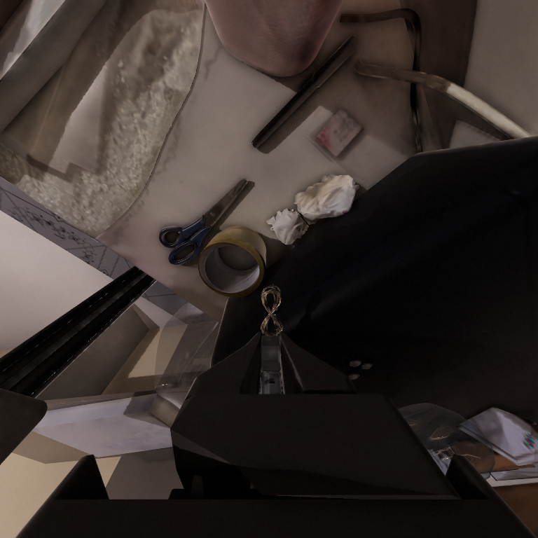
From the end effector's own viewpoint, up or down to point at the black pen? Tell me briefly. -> The answer is up.
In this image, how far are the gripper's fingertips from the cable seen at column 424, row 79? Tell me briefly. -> The fingertips are 292 mm from the cable seen at column 424, row 79.
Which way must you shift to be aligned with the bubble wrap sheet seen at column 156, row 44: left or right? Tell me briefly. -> Left, judging by the image.
